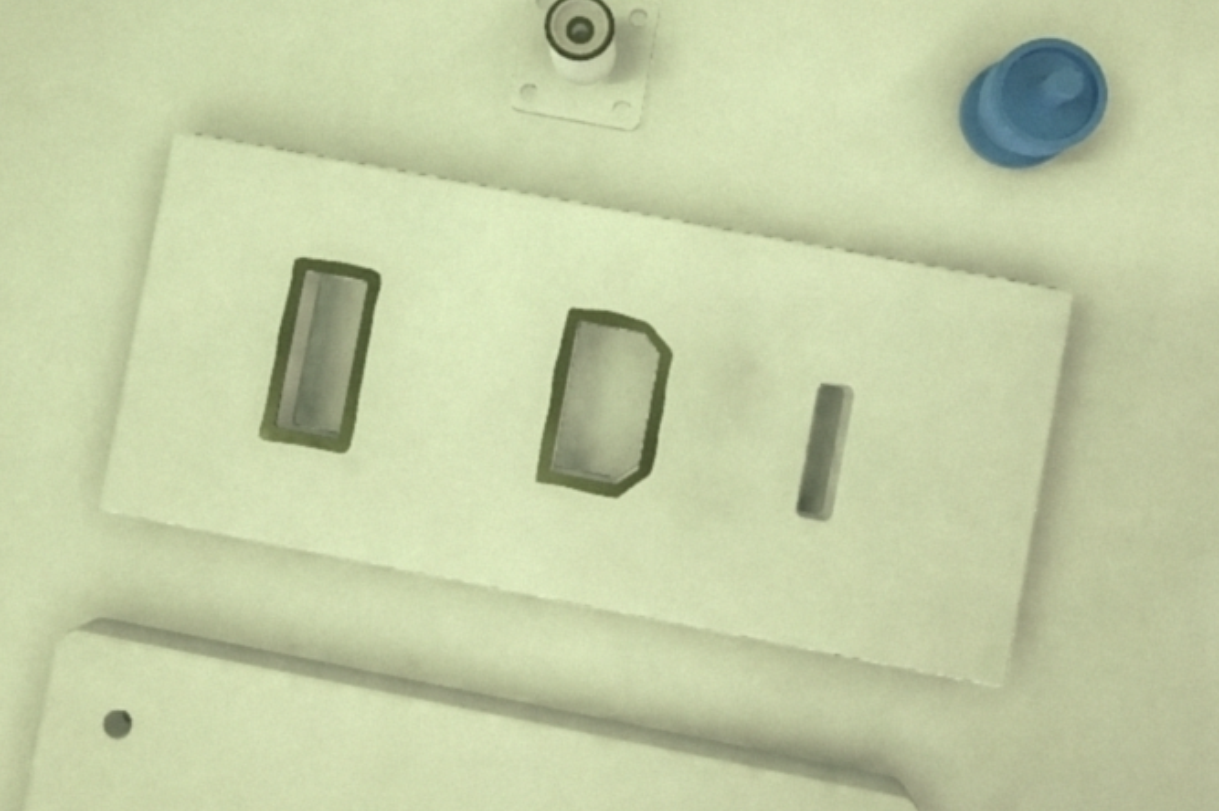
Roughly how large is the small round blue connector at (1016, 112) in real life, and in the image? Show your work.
Physical size: about 1.9 cm
Edge pixels: (966, 142), (1098, 65)
Size in pixels = sqrt((1098 - 966)^2 + (142 - 65)^2) = 153 px
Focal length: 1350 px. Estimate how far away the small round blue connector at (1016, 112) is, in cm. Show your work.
Depth = focal length * physical size / size in pixels = 1350 * 1.9 / 153 = 16.8 cm
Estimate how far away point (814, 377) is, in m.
0.17
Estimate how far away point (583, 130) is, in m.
0.18
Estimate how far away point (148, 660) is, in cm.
17.2
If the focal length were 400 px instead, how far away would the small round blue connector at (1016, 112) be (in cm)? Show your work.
Depth = focal length * physical size / size in pixels = 400 * 1.9 / 153 = 5.0 cm
